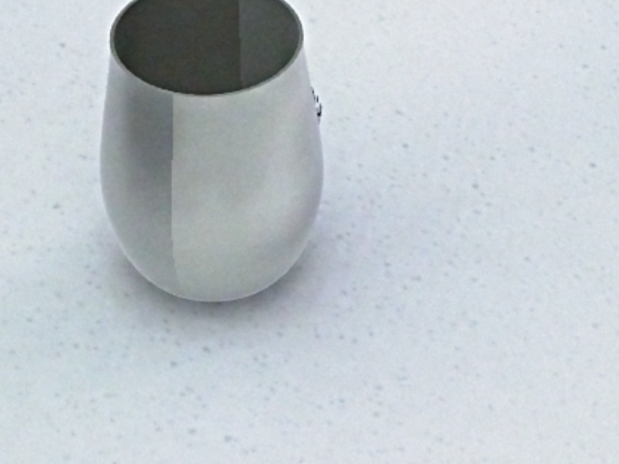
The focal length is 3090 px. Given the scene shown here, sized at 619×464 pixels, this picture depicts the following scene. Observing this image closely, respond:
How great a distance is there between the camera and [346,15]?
4.449ft

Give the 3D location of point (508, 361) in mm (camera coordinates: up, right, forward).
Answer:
(-50, 77, 1193)

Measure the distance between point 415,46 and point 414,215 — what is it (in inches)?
4.35

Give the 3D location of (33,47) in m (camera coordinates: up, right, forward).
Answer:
(0.080, -0.119, 1.341)

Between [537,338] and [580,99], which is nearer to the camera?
[537,338]

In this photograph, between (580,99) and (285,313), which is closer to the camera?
(285,313)

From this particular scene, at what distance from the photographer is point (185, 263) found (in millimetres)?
1186

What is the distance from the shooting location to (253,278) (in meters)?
1.20

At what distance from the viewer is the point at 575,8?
4.458 feet

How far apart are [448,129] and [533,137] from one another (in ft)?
0.12

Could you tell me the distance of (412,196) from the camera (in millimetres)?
1266

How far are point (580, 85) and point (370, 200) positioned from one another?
0.12 metres

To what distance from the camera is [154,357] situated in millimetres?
1196

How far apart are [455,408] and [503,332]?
0.153ft

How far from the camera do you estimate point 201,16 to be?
1204mm

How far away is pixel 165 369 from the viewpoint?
1191mm

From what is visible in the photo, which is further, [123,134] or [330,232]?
[330,232]
